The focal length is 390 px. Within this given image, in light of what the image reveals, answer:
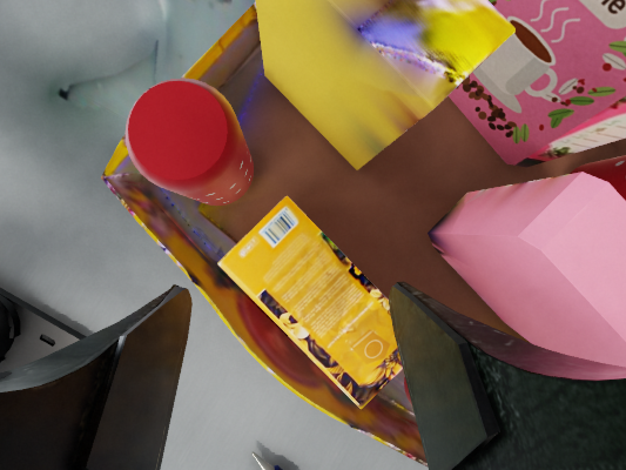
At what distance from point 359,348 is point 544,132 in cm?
19.2

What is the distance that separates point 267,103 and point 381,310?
18.8 cm

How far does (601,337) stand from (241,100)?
28.4cm

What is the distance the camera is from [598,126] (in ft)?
0.776

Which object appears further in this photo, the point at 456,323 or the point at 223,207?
the point at 223,207

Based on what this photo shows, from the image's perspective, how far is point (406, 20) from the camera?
0.520 ft

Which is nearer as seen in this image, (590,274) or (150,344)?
(150,344)

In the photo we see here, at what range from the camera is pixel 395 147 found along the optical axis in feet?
1.074

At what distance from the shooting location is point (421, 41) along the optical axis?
159 mm

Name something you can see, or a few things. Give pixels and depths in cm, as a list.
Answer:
- orange flower box (344, 341): 24.7 cm
- red cylinder (174, 114): 18.5 cm

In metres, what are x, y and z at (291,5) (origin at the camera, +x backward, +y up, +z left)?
(-0.184, 0.108, 0.010)

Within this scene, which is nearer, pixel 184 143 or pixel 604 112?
pixel 184 143

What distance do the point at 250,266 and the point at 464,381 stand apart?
16.9 cm

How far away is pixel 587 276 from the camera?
0.187 m

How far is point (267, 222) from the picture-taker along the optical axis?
0.242 m

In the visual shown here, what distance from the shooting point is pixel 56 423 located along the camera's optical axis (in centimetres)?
6.9

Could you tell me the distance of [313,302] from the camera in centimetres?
24.5

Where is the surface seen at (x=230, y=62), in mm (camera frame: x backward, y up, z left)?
(-301, 135, 65)
